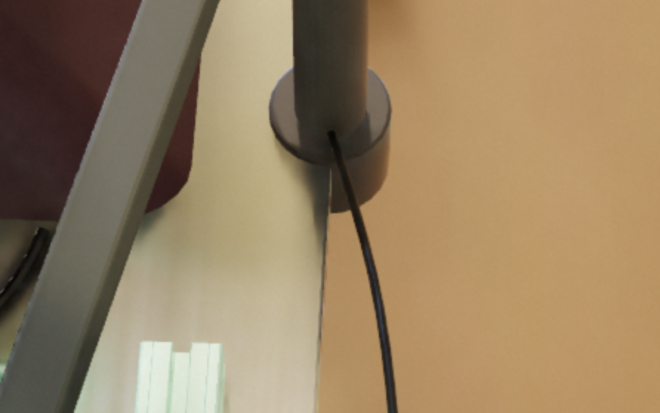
Looking at this photo, what's the depth of point (228, 80)? [feet] Leave out the unit. 3.9
What's the distance to point (468, 111) from the camera position? [feet] Leave out the unit. 6.7
Estimate depth: point (450, 175). [feet] Leave out the unit. 6.6
Give the depth of point (361, 9) relative to the camera. [feet] Leave out the unit. 3.5
